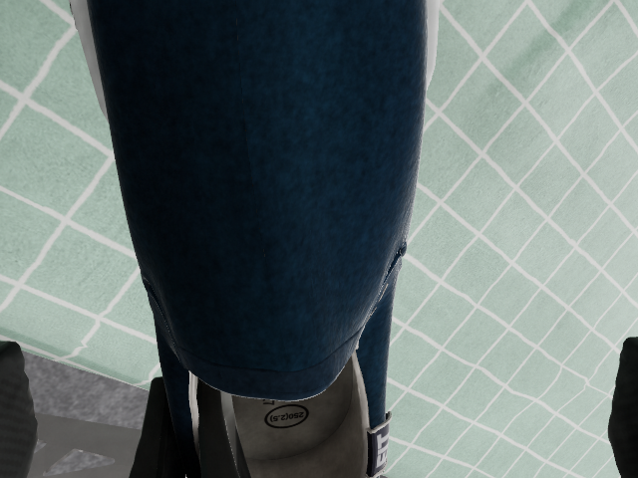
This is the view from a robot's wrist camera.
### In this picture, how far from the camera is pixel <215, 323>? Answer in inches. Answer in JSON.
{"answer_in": 6.3}

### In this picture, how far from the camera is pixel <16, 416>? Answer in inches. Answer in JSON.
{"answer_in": 4.6}

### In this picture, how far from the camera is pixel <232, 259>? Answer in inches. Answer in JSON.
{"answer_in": 6.2}

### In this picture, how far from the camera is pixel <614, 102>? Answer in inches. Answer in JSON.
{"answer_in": 18.8}

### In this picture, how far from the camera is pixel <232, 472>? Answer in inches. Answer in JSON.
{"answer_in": 8.0}

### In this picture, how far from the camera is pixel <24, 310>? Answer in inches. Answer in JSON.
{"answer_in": 13.9}

